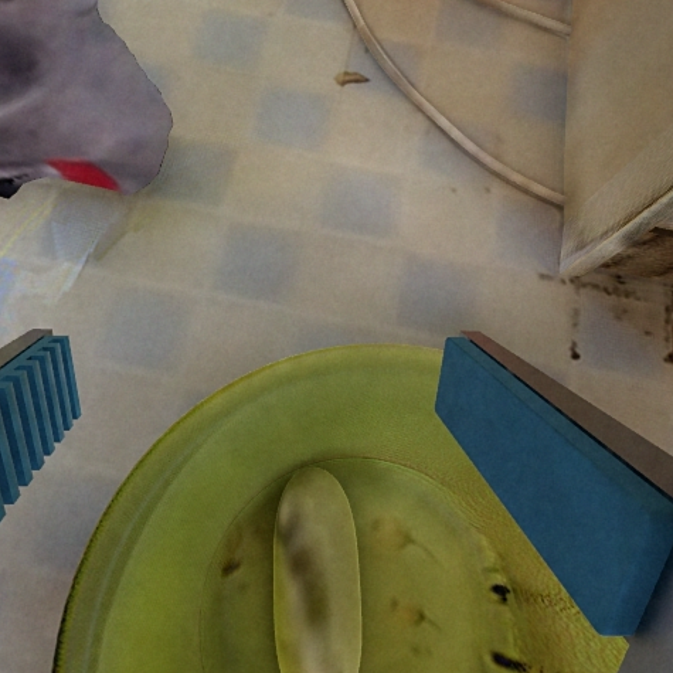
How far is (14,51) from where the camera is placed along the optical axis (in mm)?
357

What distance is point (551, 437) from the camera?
2.26 inches

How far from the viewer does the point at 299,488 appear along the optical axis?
286 mm

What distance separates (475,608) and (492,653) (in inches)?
1.07

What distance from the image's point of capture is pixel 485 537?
32.0 centimetres

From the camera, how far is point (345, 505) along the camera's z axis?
0.951ft

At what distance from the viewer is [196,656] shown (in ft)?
0.849

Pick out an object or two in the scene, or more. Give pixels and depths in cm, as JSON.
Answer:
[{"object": "grey cloth", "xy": [88, 108], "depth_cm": 34.1}]

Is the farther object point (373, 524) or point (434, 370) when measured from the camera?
point (373, 524)

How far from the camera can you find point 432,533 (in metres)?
0.329

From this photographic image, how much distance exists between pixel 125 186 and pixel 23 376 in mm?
358

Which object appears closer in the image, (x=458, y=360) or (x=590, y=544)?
(x=590, y=544)

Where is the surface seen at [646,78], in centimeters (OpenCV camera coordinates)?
(20.6, -17.3, 36.3)

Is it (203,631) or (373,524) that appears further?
(373,524)

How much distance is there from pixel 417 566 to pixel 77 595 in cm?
22.1

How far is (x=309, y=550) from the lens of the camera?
0.266 metres

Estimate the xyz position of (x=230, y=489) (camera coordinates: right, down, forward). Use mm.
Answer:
(-66, 94, 268)

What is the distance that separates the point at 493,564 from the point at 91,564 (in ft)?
0.837
